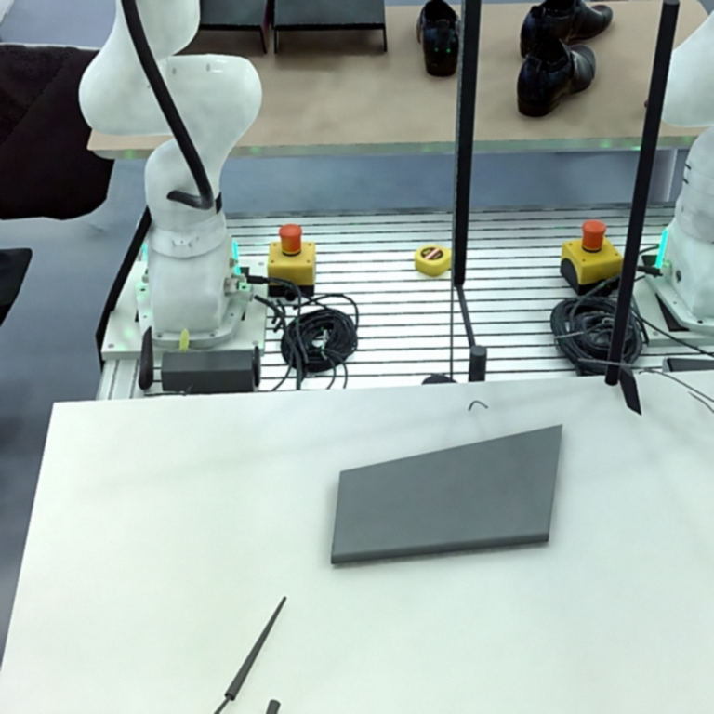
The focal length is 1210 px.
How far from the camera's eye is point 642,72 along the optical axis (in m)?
2.28

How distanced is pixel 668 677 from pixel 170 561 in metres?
0.55

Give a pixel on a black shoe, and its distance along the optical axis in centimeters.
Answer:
(542, 70), 208.5 centimeters

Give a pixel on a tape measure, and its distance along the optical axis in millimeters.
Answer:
(434, 261), 1975 millimeters

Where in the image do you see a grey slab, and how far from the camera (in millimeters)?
(367, 520), 1372 millimeters

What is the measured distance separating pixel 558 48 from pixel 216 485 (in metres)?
1.19

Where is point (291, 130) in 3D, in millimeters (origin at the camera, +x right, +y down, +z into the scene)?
(-114, -395, 2105)

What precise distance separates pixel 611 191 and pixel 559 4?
4.494ft

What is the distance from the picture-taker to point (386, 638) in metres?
1.26

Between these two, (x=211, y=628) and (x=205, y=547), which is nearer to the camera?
(x=211, y=628)

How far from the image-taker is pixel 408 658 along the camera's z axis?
1.24m

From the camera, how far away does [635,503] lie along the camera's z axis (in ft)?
4.63

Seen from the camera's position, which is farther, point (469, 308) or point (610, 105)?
point (610, 105)

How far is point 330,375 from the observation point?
1.79 metres

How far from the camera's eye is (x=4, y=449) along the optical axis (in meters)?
2.78

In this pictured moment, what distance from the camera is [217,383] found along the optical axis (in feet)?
5.74

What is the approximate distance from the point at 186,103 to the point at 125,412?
44.9cm

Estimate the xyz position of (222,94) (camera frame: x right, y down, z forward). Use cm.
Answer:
(-18.7, -36.6, 168.1)

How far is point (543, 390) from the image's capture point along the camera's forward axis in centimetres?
157.5

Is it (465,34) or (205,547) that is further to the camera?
(465,34)
